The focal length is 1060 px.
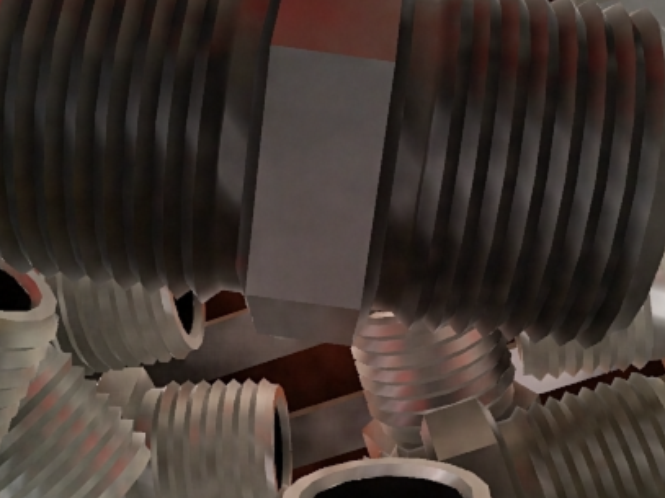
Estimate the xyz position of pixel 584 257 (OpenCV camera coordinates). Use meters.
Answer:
(0.016, 0.001, 0.069)

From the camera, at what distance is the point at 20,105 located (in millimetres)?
67

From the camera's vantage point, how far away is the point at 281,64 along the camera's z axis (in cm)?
6.4

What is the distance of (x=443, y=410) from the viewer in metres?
0.119

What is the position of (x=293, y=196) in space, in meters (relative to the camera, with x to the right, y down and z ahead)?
(-0.002, -0.003, 0.067)

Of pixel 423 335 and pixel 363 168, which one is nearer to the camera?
pixel 363 168

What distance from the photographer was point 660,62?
0.069 metres

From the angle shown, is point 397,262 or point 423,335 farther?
point 423,335

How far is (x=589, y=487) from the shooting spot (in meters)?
0.105

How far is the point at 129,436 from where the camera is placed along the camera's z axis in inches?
4.61

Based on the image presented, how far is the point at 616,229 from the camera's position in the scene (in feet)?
0.221

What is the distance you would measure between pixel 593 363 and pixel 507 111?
66 millimetres

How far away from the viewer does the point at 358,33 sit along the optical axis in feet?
0.216

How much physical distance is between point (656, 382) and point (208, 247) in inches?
2.42

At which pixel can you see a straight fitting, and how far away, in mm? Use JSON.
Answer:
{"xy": [198, 177], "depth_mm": 68}

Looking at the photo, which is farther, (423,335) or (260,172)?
(423,335)
